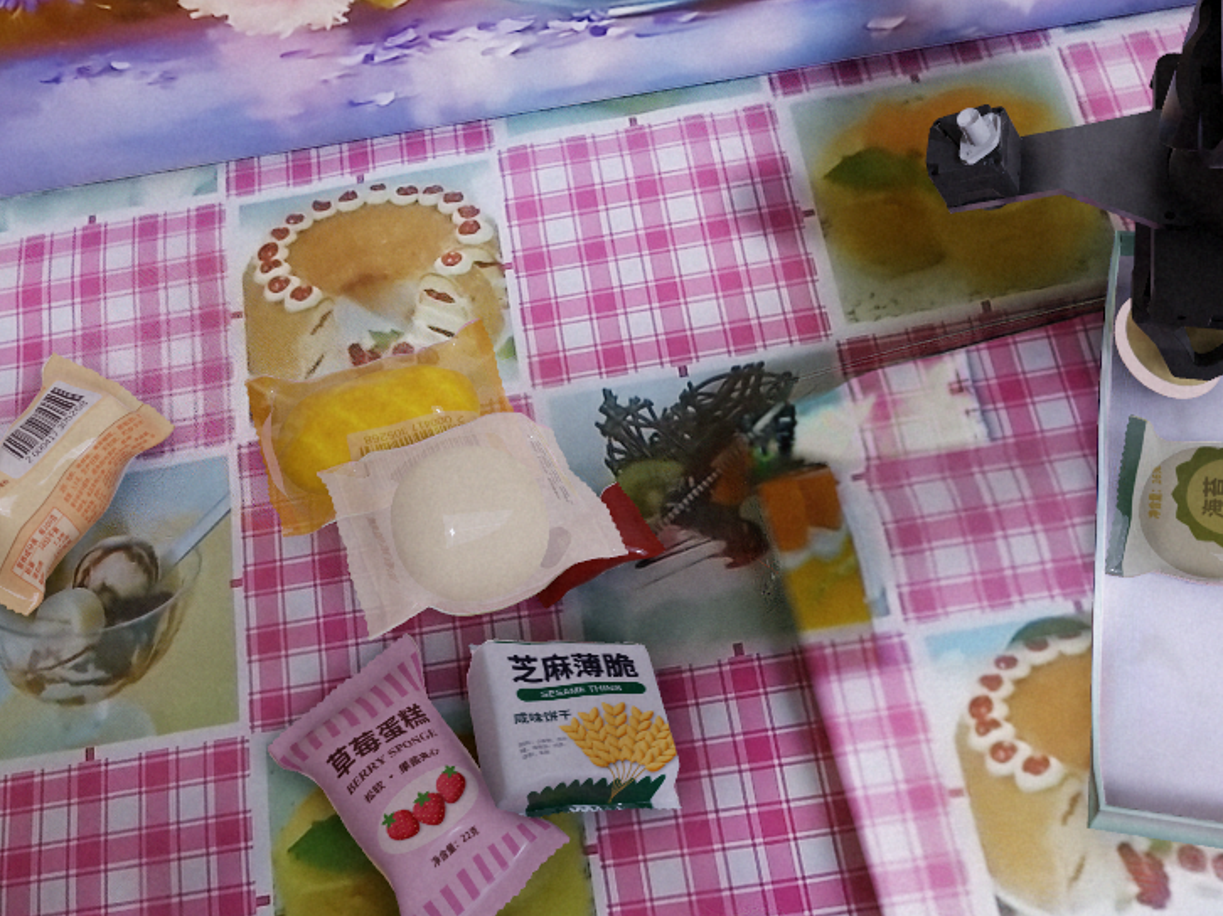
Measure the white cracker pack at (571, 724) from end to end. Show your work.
Real span ≈ 7.0 cm
Edges: (473, 731), (666, 719)
Apparent span = sqrt((666 - 473)^2 + (731 - 719)^2) = 193 px
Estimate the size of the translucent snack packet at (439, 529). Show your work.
Real span ≈ 9.7 cm
Edges: (347, 560), (584, 482)
Apparent span = sqrt((584 - 347)^2 + (560 - 482)^2) = 250 px
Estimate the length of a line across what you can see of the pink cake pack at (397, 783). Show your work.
Real span ≈ 10.1 cm
Edges: (328, 695), (497, 910)
Apparent span = sqrt((497 - 328)^2 + (910 - 695)^2) = 273 px
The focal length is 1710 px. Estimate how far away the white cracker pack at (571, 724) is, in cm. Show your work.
Distance from the camera = focal length * real span / apparent span = 1710 * 7.0 / 193 = 62.0 cm
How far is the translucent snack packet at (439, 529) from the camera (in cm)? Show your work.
Distance from the camera = focal length * real span / apparent span = 1710 * 9.7 / 250 = 66.3 cm
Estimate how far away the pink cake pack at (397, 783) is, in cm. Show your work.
Distance from the camera = focal length * real span / apparent span = 1710 * 10.1 / 273 = 63.3 cm
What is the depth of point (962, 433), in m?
0.67
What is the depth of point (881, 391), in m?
0.69
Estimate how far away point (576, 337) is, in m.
0.72
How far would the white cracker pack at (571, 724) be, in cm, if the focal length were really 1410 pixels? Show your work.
Distance from the camera = focal length * real span / apparent span = 1410 * 7.0 / 193 = 51.1 cm
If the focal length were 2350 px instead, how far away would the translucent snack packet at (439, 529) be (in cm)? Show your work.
Distance from the camera = focal length * real span / apparent span = 2350 * 9.7 / 250 = 91.2 cm
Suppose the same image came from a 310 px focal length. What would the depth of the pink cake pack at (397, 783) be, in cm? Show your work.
Distance from the camera = focal length * real span / apparent span = 310 * 10.1 / 273 = 11.5 cm
